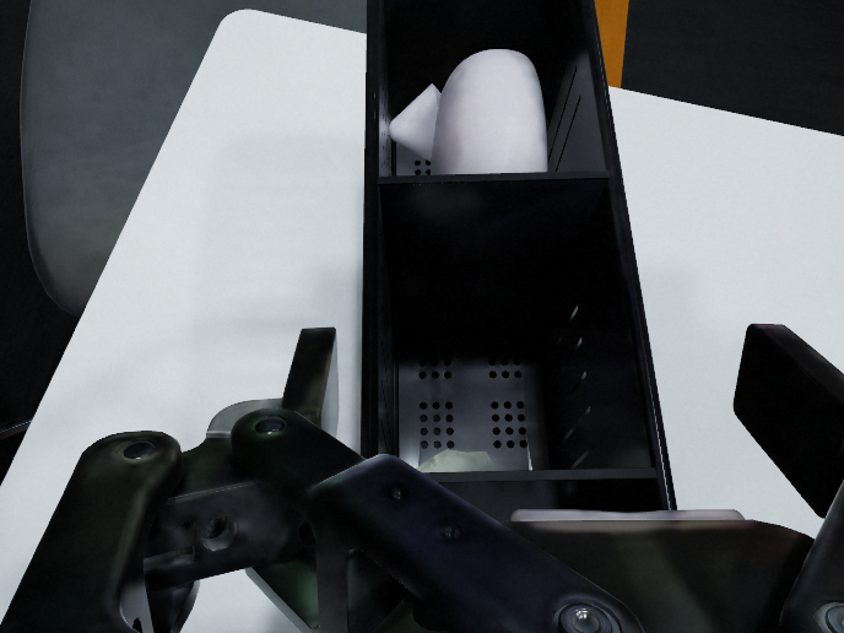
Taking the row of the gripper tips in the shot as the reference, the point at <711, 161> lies above it.
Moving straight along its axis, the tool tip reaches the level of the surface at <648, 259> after 12.5 centimetres.
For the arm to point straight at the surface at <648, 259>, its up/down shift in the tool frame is 2.4 centimetres down.
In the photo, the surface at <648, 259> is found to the right of the gripper.
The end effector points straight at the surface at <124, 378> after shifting 13.0 centimetres to the left and 5.7 centimetres down.
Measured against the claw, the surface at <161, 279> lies left.
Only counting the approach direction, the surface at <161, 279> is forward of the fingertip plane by 11.8 centimetres.
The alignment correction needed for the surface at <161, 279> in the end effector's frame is 12.1 centimetres to the left and 2.9 centimetres down.
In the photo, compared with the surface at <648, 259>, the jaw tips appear lower.
